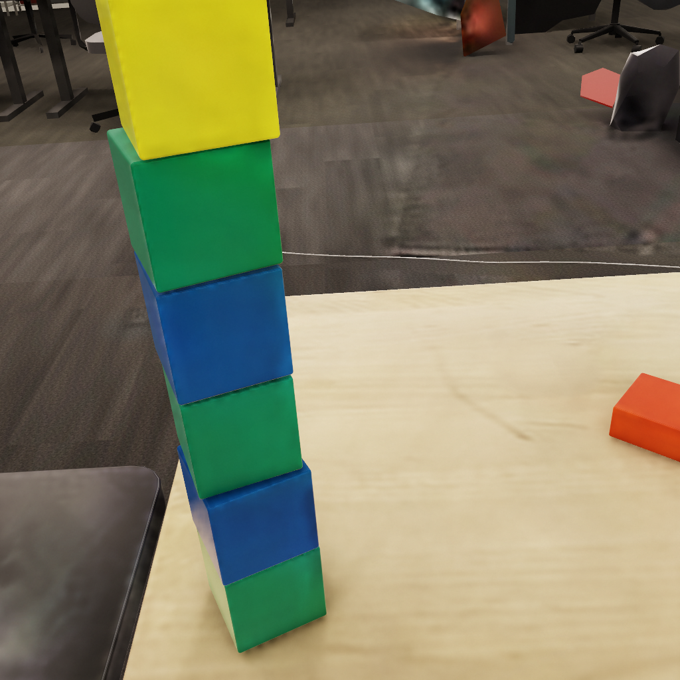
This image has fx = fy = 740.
The actual distance between point (422, 466) and point (68, 443) is close to 64 inches.
Along the camera's viewing axis, point (68, 443) is 69 inches out.
In terms of distance to the camera, between point (257, 554) and point (216, 226) the larger belongs to point (257, 554).
Looking through the camera, point (52, 651) is about 14 inches away.
The offset in depth of point (470, 412) relative to point (317, 679) is 4 inches.
